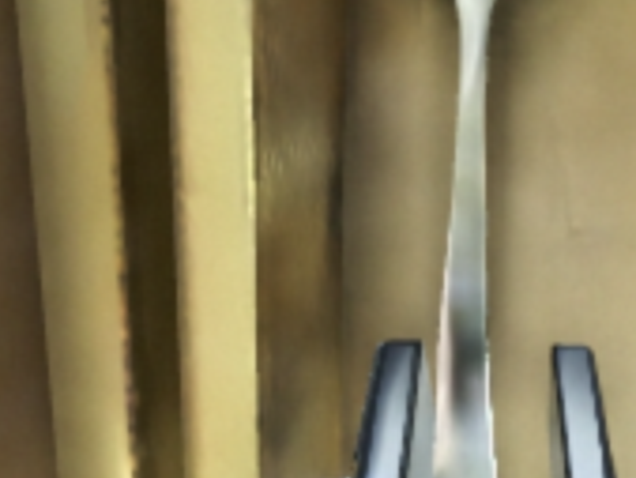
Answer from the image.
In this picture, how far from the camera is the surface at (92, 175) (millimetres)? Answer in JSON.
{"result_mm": 99}
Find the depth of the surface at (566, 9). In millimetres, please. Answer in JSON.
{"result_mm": 96}
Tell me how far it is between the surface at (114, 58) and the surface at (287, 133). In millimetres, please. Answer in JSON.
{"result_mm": 24}
